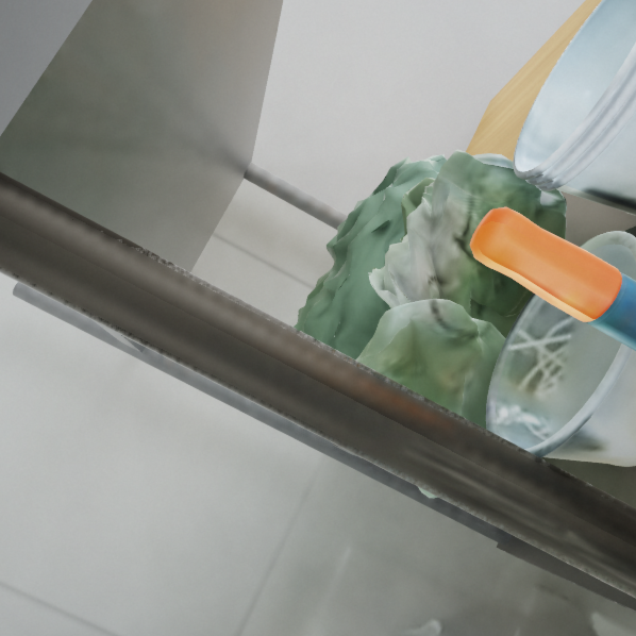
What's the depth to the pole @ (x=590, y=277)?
295mm
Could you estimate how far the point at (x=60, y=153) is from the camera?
390mm
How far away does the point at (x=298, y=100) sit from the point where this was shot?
1419mm
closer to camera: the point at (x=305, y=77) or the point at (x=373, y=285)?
The point at (x=373, y=285)
